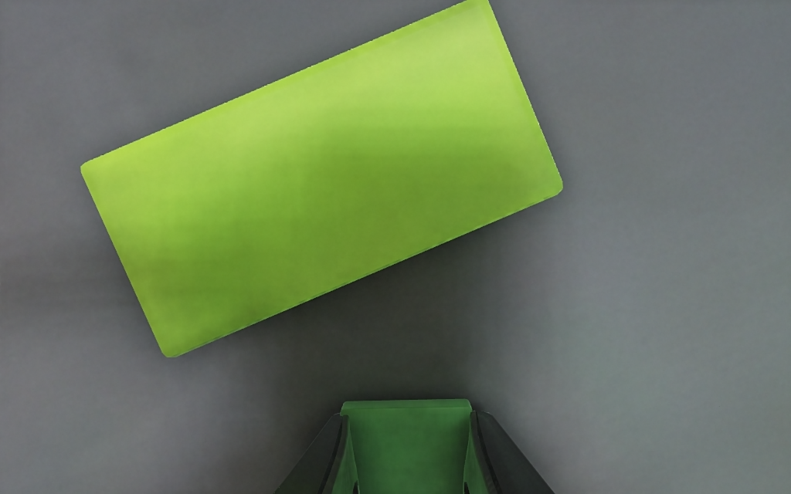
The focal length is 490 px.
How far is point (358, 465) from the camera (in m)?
0.093
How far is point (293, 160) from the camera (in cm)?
6.7
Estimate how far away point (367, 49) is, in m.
0.067
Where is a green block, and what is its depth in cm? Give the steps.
Location: (359, 189)
Opposite edges: (122, 263), (525, 91)
Size in the image = √((525 − 122)² + (263 − 91)²) = 438 px
True size ≈ 6.1 cm
Depth = focal length × true size ÷ size in the image = 490 × 6.1 ÷ 438 = 6.8 cm
